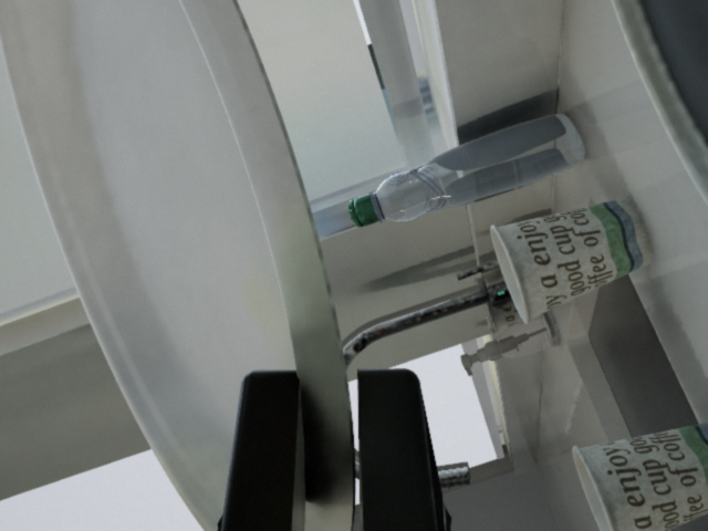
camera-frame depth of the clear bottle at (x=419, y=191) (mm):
739
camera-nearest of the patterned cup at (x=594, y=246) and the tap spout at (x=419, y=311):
patterned cup
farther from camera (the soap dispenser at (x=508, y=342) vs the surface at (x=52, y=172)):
soap dispenser at (x=508, y=342)
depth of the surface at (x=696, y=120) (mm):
393
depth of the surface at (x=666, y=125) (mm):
402
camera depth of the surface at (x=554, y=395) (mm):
1737
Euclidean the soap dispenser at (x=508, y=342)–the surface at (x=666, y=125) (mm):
966
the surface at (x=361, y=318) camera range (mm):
1216
